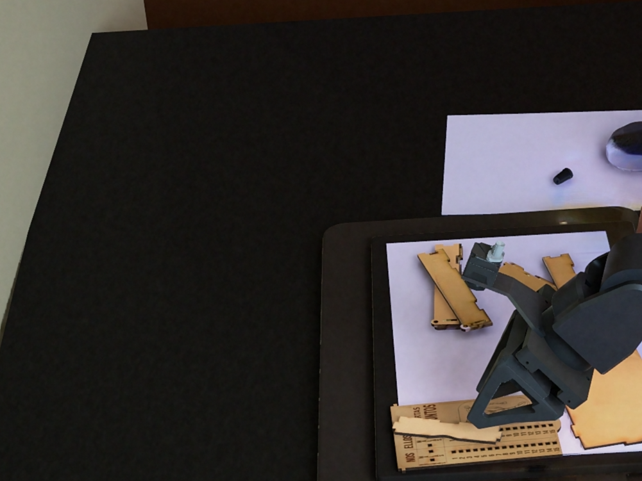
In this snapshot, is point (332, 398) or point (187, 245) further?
point (187, 245)

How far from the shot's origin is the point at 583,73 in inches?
82.60

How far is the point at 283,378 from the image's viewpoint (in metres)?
1.645

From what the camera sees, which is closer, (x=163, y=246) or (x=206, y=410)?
(x=206, y=410)

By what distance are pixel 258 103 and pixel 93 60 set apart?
251mm

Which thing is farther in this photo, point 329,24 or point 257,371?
point 329,24

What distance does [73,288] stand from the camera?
5.903ft

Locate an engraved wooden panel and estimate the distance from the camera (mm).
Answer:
[522, 448], 1479 mm

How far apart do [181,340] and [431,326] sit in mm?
240

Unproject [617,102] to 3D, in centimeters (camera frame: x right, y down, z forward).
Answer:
(32.9, -15.3, 203.2)

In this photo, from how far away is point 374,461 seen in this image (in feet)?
4.938

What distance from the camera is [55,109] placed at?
206.1 centimetres

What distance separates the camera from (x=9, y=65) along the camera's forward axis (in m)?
1.853

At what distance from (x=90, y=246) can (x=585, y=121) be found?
0.558 m

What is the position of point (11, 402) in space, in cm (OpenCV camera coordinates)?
(-27.9, 14.6, 164.7)

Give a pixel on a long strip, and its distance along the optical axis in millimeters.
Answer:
(446,316), 1641 millimeters

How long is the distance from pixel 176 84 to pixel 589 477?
2.869ft

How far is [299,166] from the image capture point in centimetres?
196.8

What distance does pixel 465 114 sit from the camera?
6.681ft
